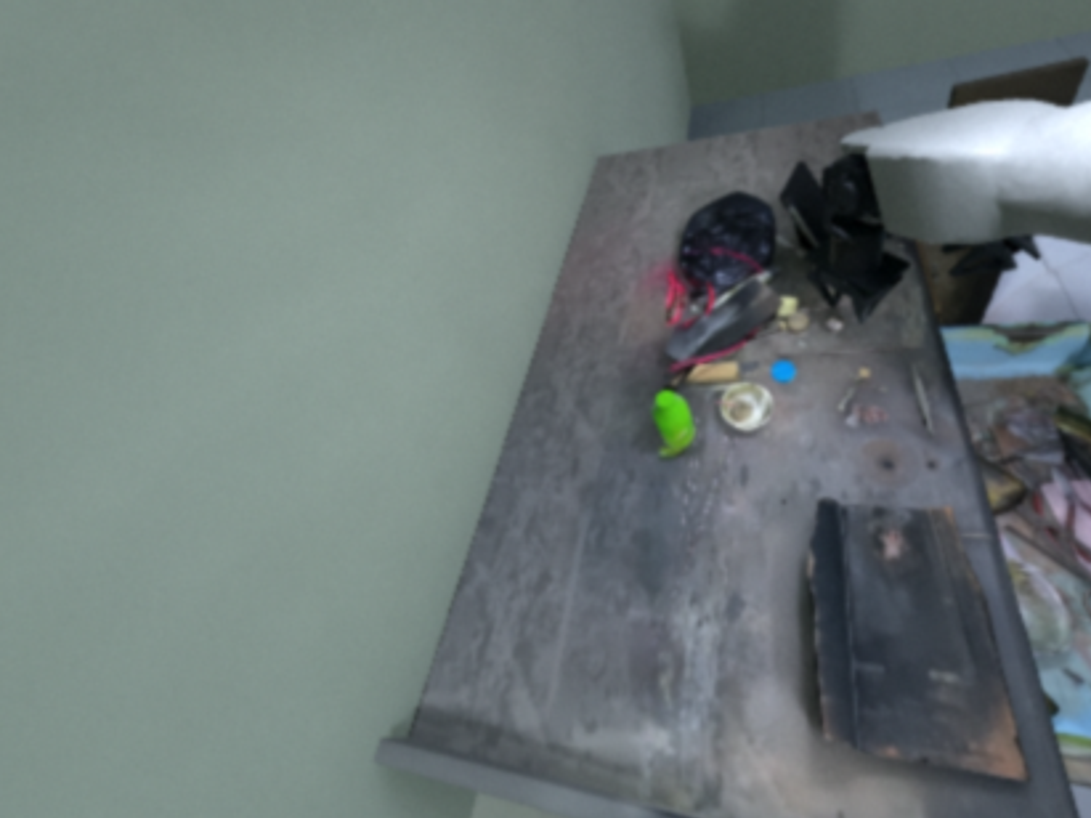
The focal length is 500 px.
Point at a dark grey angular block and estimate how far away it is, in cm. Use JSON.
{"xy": [733, 322], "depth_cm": 72.8}
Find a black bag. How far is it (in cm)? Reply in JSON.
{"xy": [752, 229], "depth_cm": 84.4}
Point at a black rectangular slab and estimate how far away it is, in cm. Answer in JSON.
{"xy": [948, 694], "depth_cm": 43.2}
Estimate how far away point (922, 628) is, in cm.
46.7
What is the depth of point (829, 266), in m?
0.620
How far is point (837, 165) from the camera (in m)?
0.509
